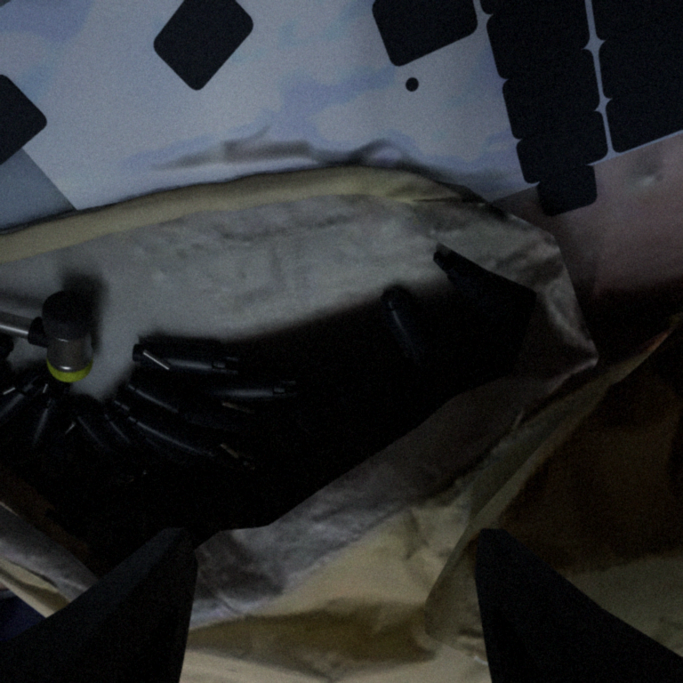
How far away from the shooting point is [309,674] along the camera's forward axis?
363mm

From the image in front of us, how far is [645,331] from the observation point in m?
0.34

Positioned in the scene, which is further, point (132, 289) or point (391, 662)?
point (391, 662)

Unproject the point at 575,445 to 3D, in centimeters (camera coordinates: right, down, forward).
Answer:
(11.7, 5.2, 28.8)

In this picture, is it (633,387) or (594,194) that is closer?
(594,194)

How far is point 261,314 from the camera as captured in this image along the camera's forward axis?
33.0 cm

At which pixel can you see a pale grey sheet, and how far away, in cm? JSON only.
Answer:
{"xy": [28, 180], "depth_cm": 27.5}

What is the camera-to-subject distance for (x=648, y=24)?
0.23m

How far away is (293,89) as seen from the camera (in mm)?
248

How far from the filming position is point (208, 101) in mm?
249

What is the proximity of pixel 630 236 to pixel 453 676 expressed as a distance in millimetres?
288

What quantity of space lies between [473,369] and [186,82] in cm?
20.6

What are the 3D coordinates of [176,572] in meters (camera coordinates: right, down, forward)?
(-0.030, 0.042, 0.105)

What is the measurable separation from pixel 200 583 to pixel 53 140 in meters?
0.23

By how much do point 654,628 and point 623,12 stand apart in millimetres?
241

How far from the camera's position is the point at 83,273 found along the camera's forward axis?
30.8 centimetres

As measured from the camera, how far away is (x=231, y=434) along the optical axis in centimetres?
40.4

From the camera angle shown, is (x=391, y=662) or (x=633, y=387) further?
(x=391, y=662)
